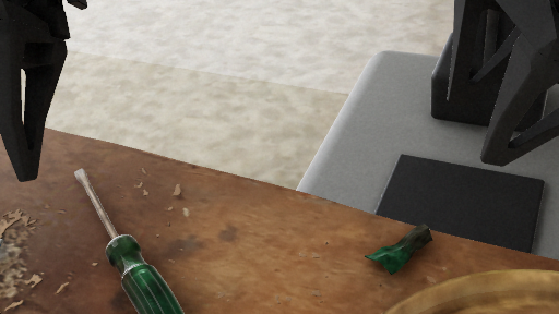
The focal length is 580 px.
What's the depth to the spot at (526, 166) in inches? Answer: 31.9 inches
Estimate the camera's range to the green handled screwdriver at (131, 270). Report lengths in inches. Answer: 15.1 inches
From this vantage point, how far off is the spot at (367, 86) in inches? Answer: 39.3 inches
